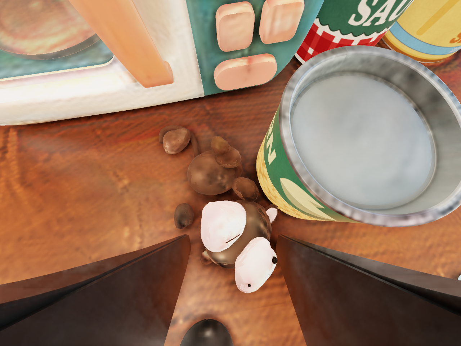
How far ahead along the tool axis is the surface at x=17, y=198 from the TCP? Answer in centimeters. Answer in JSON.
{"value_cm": 1.9}
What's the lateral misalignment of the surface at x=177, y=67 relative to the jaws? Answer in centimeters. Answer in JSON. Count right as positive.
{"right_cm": -3.1}
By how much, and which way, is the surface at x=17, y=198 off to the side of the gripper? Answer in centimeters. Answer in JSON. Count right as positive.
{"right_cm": -13.6}
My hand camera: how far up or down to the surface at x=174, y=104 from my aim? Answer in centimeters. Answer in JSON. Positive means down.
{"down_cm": -6.5}
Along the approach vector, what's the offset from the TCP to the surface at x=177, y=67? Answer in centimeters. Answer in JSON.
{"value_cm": 4.4}
